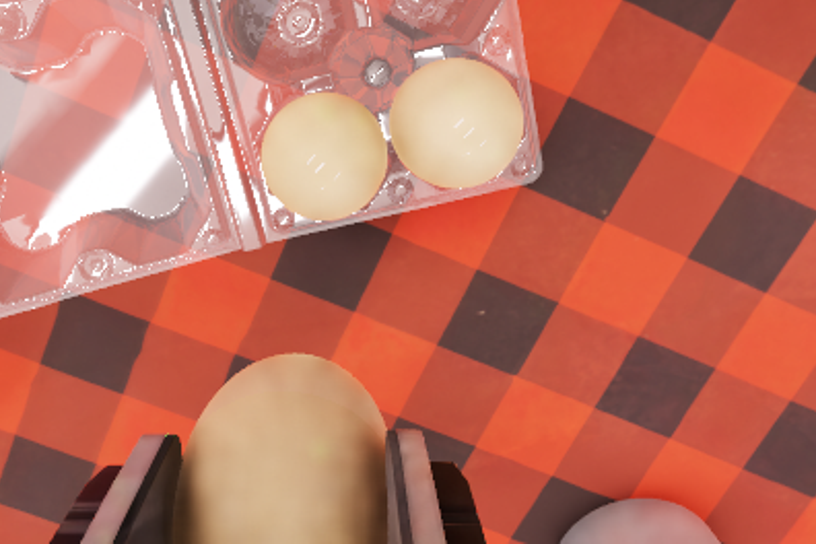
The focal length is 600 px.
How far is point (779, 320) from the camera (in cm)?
26.8
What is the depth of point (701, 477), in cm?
28.8
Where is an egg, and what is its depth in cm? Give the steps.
Pixel: (324, 165)
Opposite edges: (324, 93), (324, 220)
Span in the image = 220 − 93 = 127 px
Actual span ≈ 4.2 cm
Distance from the camera = focal length × actual span ÷ span in the image = 600 × 4.2 ÷ 127 = 19.8 cm
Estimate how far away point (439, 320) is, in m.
0.27
